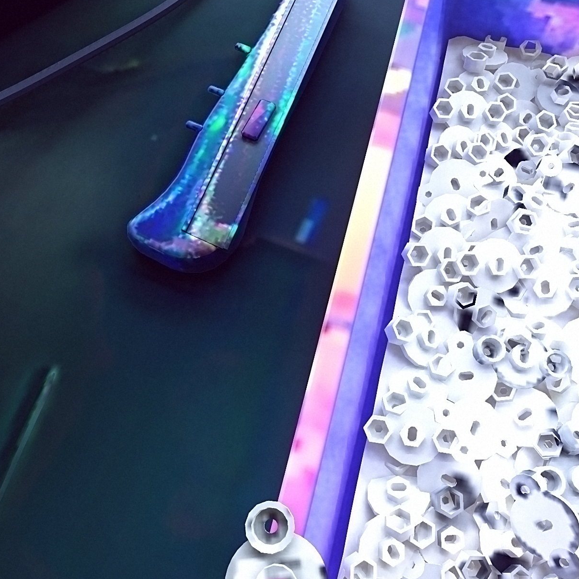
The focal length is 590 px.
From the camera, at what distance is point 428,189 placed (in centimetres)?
21.3

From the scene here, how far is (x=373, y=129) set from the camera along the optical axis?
171 millimetres

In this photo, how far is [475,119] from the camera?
22.8cm

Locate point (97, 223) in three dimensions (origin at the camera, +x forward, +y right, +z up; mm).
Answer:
(231, -75, 26)

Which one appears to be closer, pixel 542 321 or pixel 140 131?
pixel 542 321

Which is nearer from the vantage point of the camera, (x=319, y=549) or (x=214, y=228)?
(x=319, y=549)

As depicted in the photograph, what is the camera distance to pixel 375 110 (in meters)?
0.249

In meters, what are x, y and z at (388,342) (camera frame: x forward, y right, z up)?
(0.192, 0.032, -0.017)

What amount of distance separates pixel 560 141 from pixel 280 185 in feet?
0.347

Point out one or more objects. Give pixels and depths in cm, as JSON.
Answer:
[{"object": "blue utility knife", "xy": [211, 202], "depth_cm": 21.5}, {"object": "white plastic component", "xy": [533, 360], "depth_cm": 17.9}, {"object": "dark grey cable", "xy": [91, 48], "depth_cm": 23.6}]

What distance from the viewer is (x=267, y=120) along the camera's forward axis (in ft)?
0.738

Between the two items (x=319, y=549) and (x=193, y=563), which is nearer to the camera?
(x=319, y=549)

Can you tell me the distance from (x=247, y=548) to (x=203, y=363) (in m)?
0.111

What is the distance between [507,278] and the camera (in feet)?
0.648

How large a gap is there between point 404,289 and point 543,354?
1.89 inches

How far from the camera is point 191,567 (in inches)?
7.47

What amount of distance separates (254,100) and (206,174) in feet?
0.121

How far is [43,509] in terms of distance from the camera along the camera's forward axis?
19.5cm
